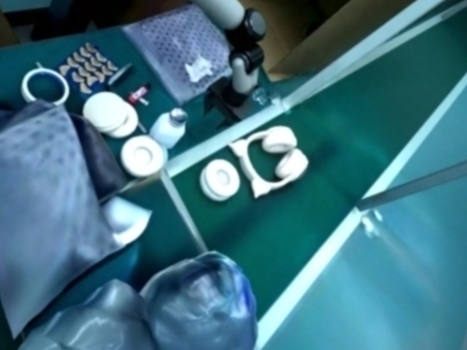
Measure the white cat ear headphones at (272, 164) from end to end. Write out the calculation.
Physical size: about 15.8 cm
Opposite edges: (258, 132), (282, 185)
Size in the image = sqrt((282 - 258)^2 + (185 - 132)^2) = 58 px
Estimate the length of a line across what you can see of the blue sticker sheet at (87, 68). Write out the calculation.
Physical size: about 10.4 cm
Opposite edges: (72, 53), (104, 85)
Size in the image = sqrt((104 - 72)^2 + (85 - 53)^2) = 45 px
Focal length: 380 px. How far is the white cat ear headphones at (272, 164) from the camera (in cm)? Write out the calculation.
Depth = focal length * physical size / size in the image = 380 * 15.8 / 58 = 103.5 cm
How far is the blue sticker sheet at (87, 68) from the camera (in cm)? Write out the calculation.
Depth = focal length * physical size / size in the image = 380 * 10.4 / 45 = 87.8 cm
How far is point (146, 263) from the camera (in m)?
0.708
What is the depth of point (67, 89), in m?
0.835
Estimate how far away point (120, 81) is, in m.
0.938
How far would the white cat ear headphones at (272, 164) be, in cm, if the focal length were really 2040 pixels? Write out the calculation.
Depth = focal length * physical size / size in the image = 2040 * 15.8 / 58 = 555.7 cm
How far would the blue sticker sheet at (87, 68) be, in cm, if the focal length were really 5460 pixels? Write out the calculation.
Depth = focal length * physical size / size in the image = 5460 * 10.4 / 45 = 1261.9 cm
